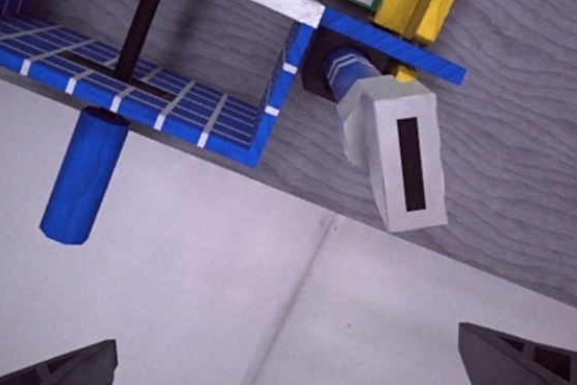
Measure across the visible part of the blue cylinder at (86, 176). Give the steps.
Physical size ≈ 1.5 cm
Edges: (60, 167), (108, 185)
Apparent size = sqrt((108 - 60)^2 + (185 - 167)^2) = 51 px
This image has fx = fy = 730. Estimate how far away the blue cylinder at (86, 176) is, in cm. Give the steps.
Depth = focal length * physical size / apparent size = 730 * 1.5 / 51 = 21.5 cm
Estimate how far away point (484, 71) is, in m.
0.258
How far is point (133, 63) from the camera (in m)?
0.211
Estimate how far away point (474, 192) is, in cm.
26.9
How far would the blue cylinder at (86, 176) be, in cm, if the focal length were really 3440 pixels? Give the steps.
Depth = focal length * physical size / apparent size = 3440 * 1.5 / 51 = 101.2 cm
